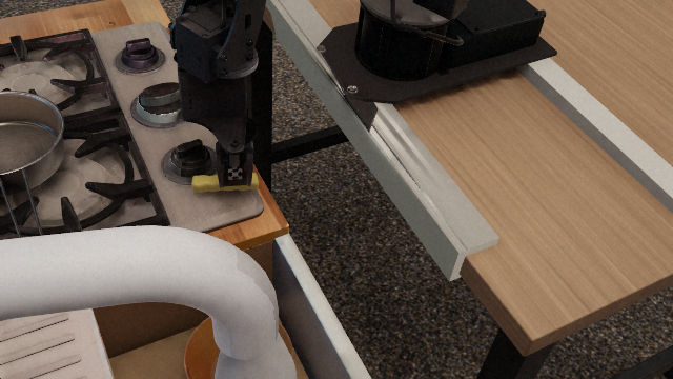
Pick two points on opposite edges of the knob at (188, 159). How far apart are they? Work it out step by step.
Actual size ≈ 3.6 cm
Edges: (169, 166), (210, 153)
Apparent size = √((210 − 169)² + (166 − 153)²) = 43 px
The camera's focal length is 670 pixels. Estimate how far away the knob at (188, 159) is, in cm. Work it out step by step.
Depth = focal length × actual size ÷ apparent size = 670 × 3.6 ÷ 43 = 56.1 cm
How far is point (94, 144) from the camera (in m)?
0.554
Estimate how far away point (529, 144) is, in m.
0.644
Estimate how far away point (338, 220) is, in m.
1.263
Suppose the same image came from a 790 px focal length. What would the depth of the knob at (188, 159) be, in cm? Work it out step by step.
Depth = focal length × actual size ÷ apparent size = 790 × 3.6 ÷ 43 = 66.1 cm
